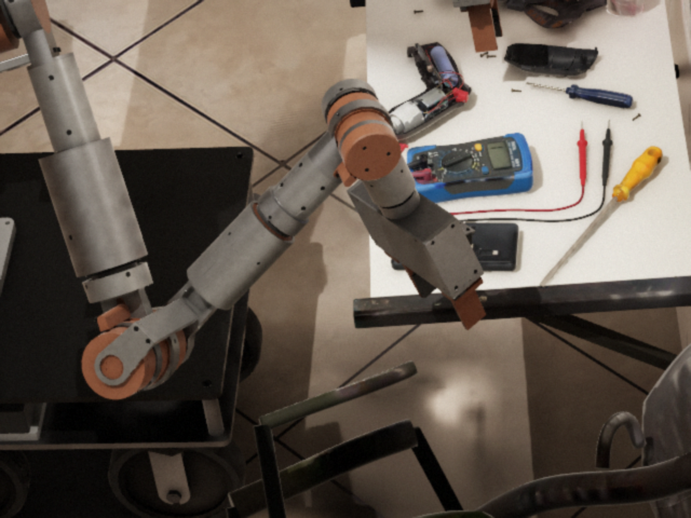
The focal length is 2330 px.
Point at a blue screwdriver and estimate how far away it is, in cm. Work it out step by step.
Position in the image: (625, 101)
Endpoints: (527, 82), (632, 102)
Span in pixels = √((632 - 527)² + (102 - 82)²) = 107 px
True span ≈ 13.6 cm
Depth = focal length × true span / span in pixels = 2330 × 13.6 / 107 = 296.1 cm
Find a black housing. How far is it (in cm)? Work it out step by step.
Position in the image: (563, 60)
Endpoints: (504, 57), (593, 62)
Span in pixels = √((593 - 504)² + (62 - 57)²) = 89 px
True span ≈ 11.1 cm
Depth = focal length × true span / span in pixels = 2330 × 11.1 / 89 = 290.6 cm
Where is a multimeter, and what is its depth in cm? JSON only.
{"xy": [463, 169], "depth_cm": 273.6}
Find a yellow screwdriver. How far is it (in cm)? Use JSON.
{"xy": [647, 168], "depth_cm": 272.7}
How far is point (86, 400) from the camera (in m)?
2.959
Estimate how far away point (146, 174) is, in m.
3.246
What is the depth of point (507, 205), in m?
2.735
